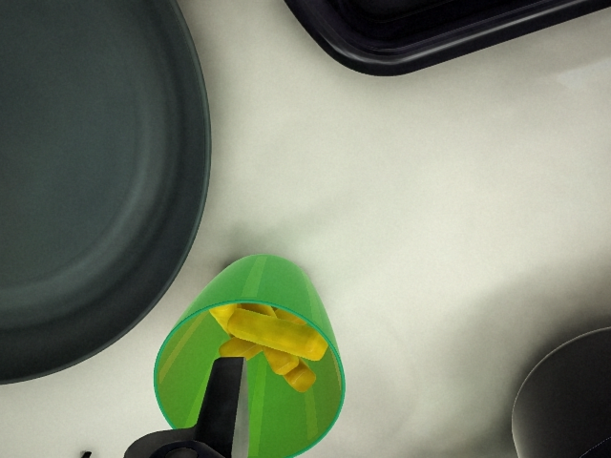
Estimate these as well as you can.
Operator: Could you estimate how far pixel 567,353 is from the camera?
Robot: It's 35.1 cm away.
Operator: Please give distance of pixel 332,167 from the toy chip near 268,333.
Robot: Roughly 8.5 cm.
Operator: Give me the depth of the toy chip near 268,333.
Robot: Maybe 30.8 cm.
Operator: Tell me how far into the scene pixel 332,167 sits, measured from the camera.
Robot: Approximately 34.1 cm.
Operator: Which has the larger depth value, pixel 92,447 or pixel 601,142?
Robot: Pixel 92,447 sits farther back.
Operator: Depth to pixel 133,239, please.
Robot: 34.9 cm.
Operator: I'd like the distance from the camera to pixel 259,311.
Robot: Somewhere near 33.0 cm.
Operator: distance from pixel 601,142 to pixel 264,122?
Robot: Approximately 15.4 cm.
